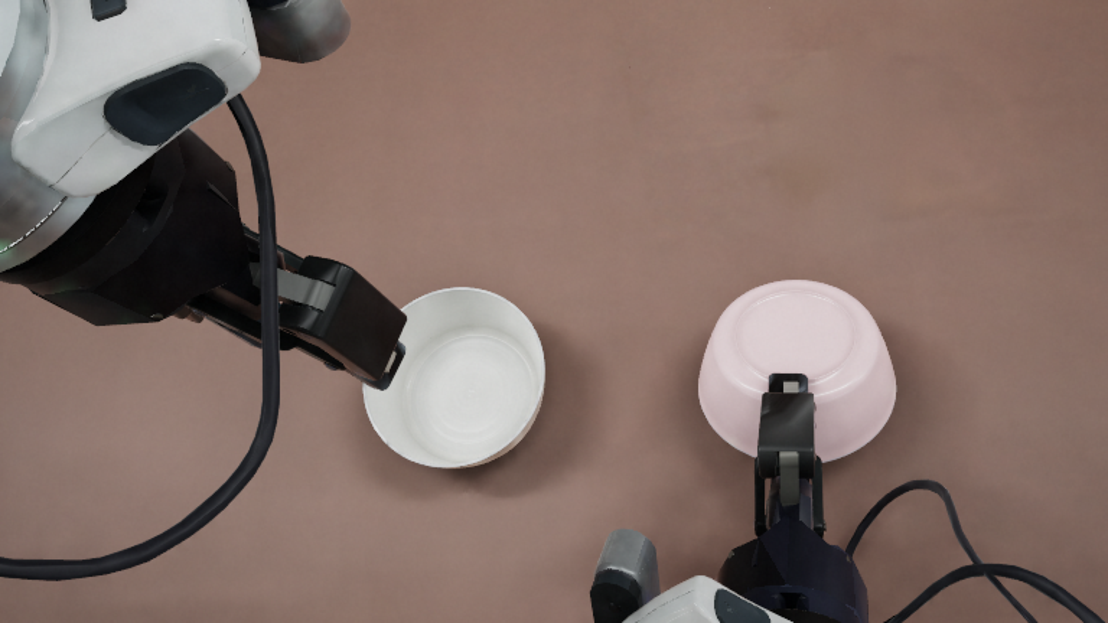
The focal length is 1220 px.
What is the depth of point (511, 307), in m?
0.785
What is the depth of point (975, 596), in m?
0.713
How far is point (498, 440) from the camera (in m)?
0.801
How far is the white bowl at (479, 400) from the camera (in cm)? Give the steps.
Physical span ≈ 11.9 cm
Edges: (418, 464), (501, 297)
Span in the image = √((501 - 418)² + (464 - 297)²) = 186 px
Depth = focal length · physical span / span in the image = 1220 · 11.9 / 186 = 78.1 cm
